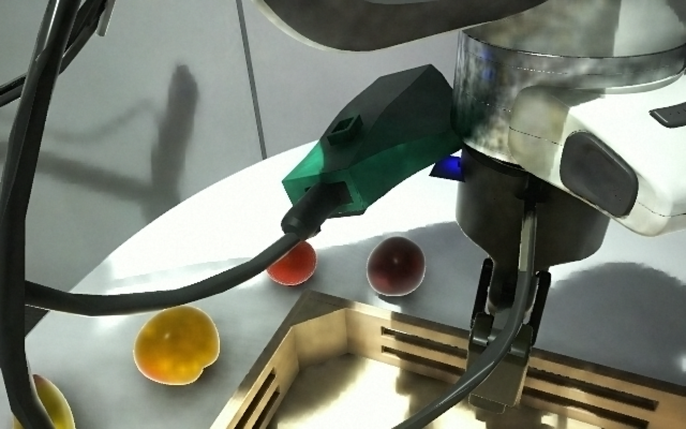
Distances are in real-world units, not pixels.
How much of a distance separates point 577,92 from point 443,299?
28.2 cm

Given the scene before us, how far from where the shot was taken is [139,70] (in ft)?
3.492

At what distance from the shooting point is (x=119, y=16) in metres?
1.004

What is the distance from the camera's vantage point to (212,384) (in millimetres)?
380

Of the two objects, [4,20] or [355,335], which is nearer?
[355,335]

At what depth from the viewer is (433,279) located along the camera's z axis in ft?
1.511

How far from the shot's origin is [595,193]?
0.588 ft

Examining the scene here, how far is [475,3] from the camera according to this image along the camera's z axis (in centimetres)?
14.8

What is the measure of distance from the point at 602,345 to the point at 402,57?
0.722 m

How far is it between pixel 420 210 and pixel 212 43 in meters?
0.666

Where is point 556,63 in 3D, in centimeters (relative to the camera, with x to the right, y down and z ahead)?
(7.6, -5.3, 18.1)

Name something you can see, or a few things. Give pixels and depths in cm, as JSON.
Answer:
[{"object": "dark red plum", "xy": [393, 269], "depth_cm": 41.5}, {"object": "orange fruit", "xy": [164, 342], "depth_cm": 35.4}]

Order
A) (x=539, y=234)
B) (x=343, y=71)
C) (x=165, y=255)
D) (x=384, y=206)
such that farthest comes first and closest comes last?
(x=343, y=71) > (x=384, y=206) > (x=165, y=255) > (x=539, y=234)

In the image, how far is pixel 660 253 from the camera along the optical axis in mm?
472

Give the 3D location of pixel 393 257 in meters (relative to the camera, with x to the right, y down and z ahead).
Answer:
(0.042, 0.036, 0.418)

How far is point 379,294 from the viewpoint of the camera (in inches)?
17.65

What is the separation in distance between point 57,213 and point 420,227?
1146 mm

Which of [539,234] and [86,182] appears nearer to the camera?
[539,234]
